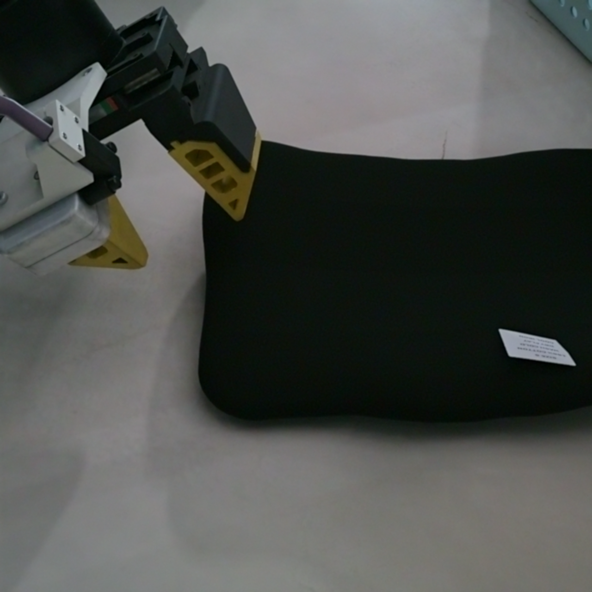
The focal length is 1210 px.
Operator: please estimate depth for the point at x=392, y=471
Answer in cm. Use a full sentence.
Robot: Relative to the camera, the point at x=392, y=471 sits at a depth of 56.1 centimeters.
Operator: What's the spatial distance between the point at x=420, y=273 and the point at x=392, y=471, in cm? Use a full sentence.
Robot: Taking depth into account, the point at x=420, y=273 and the point at x=392, y=471 are 11.3 centimeters apart.
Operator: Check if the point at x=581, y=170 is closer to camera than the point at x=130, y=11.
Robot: Yes.
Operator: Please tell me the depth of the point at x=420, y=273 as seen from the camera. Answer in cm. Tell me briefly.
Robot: The depth at the point at x=420, y=273 is 62.4 centimeters.
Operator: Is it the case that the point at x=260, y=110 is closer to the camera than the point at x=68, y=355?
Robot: No.
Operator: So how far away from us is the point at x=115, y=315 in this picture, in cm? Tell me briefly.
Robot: The depth at the point at x=115, y=315 is 62.0 centimeters.
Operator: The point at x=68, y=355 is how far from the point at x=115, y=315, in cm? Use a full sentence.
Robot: A straight line from the point at x=115, y=315 to the point at x=68, y=355 would be 3.5 centimeters long.
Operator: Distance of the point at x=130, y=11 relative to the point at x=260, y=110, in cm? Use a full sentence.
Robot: The straight-line distance between the point at x=260, y=110 and the point at x=130, y=11 is 13.4 centimeters.
